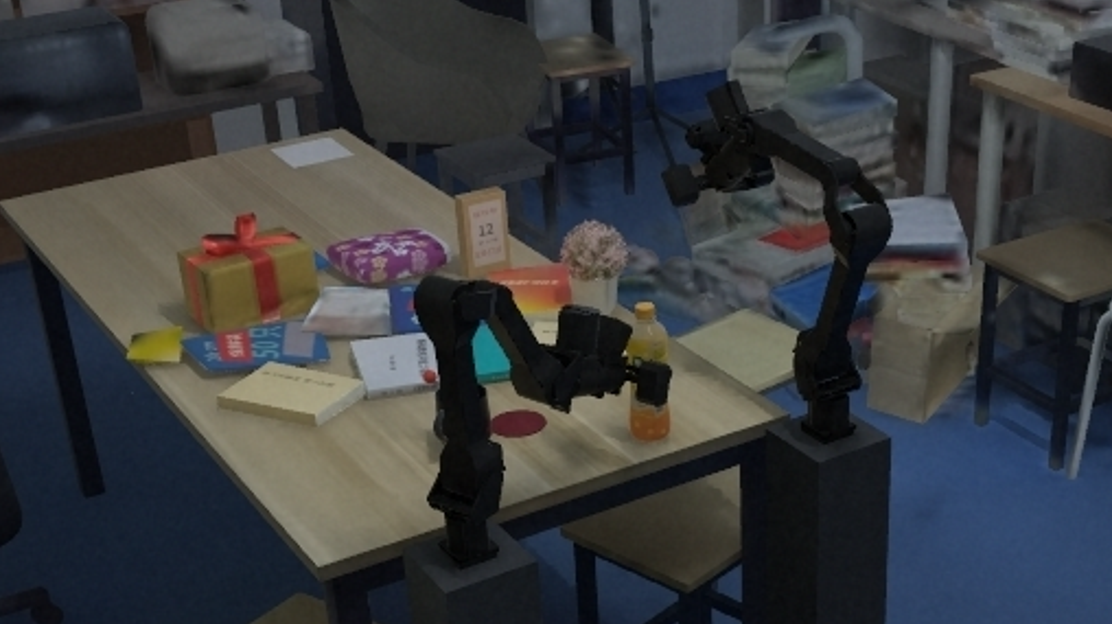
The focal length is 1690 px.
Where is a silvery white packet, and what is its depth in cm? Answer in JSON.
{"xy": [325, 316], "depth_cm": 300.1}
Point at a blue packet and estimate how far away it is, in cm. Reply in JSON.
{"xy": [294, 342], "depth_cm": 293.1}
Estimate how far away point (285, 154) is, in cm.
391.1
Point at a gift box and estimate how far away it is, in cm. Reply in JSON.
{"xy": [283, 270], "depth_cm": 304.1}
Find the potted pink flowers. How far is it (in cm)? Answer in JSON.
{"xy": [596, 261], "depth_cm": 296.6}
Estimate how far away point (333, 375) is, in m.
2.80
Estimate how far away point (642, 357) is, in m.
2.54
